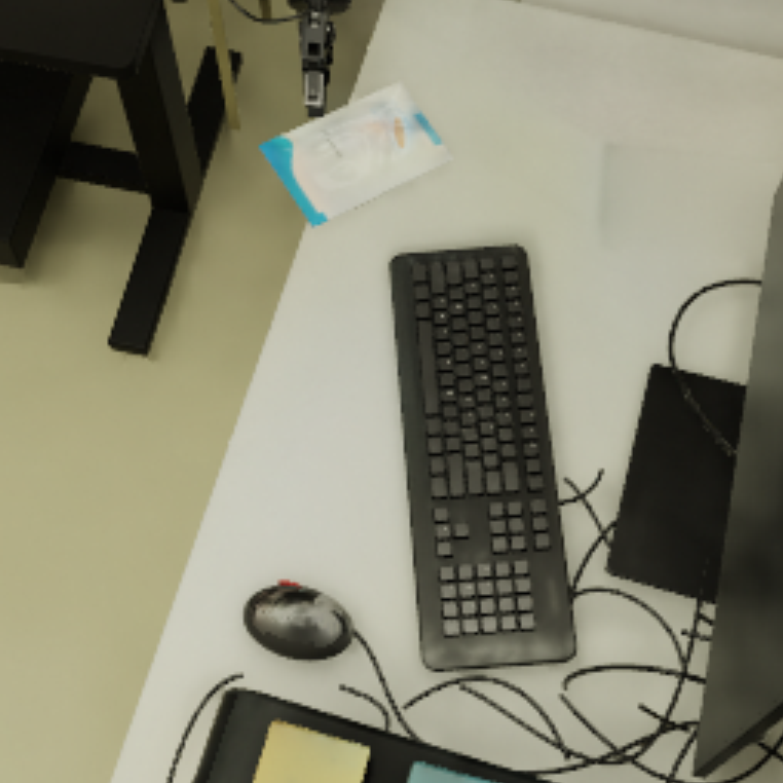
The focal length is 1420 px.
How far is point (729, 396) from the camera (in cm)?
154.4
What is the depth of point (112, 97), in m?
2.601
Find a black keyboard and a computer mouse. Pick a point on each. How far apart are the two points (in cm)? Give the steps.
Black keyboard: pixel (467, 488), depth: about 150.0 cm
Computer mouse: pixel (266, 614), depth: about 142.3 cm
Difference across the image: about 24.0 cm
Depth difference = 150.0 - 142.3 = 7.7 cm
Total distance = sqrt(difference across the image^2 + depth difference^2) = sqrt(24.0^2 + 7.7^2) = 25.2 cm
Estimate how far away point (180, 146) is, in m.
2.281
